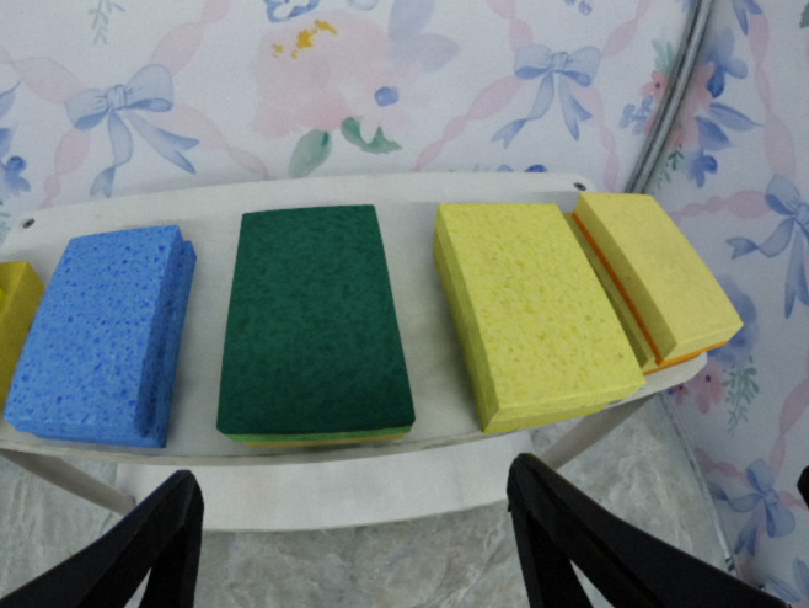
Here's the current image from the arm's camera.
Quick one: lateral offset from the jaws to the dark green cleaning sponge at (304, 347)? In inches, please. Count left as positive.
Answer:
0.7
Q: lateral offset of the deep yellow sponge at (10, 331) from the end effector's fingertips. In inches, please. Positive means left.
Answer:
7.6
Horizontal alignment with the spot at pixel (430, 355) requires moving which way, left or right?
Answer:
right
Is the blue sponge at (94, 371) left or right of the gripper, and by how much? In inches, please. Use signs: + is left.
Answer:
4.3
Estimate the sideways and vertical offset of the spot at pixel (144, 310) from the gripper's line of sight. In inches, please. Count left and down as positive.
Answer:
3.7, -0.1
What depth would a depth sensor at the camera report for the dark green cleaning sponge at (304, 347)? In inches, please.
Answer:
5.9
